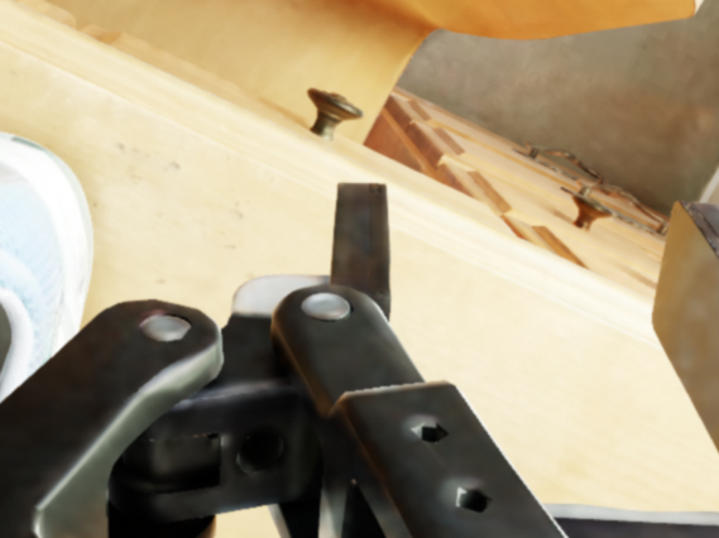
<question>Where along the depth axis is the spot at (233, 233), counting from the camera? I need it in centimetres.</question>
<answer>approximately 47.6cm</answer>
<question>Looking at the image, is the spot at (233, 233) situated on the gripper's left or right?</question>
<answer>left</answer>
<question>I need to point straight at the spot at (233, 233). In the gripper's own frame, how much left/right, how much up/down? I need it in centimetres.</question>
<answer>6.7cm to the left, 12.6cm down</answer>
